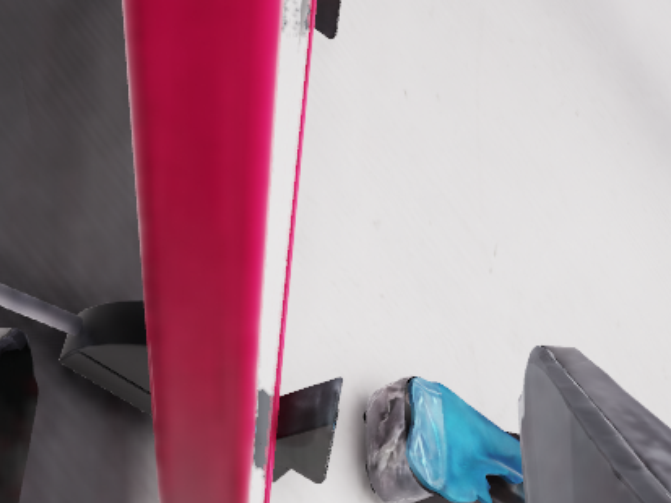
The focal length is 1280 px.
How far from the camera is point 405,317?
40.2 centimetres

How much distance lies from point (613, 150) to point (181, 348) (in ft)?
1.744

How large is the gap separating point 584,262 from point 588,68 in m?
0.123

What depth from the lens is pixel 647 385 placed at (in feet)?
1.649

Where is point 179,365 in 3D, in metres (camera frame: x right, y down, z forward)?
(-0.008, 0.006, 0.061)

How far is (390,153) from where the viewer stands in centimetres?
43.6

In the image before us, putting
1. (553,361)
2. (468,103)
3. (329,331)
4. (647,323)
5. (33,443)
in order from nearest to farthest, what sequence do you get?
(553,361) → (33,443) → (329,331) → (468,103) → (647,323)

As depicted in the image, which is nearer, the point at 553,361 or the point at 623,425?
the point at 623,425

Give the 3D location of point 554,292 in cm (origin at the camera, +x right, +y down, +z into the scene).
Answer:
(8.2, 1.5, 47.9)

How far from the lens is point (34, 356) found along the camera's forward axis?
288 millimetres

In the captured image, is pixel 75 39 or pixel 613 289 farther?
pixel 613 289

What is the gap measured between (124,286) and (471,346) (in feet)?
0.476

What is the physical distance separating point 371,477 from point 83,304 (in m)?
0.097

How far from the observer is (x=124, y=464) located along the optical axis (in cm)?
29.4

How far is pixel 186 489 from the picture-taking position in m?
0.072

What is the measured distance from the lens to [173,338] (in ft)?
0.195

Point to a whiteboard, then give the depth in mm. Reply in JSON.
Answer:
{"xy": [212, 250], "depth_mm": 54}

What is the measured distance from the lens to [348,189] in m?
0.409
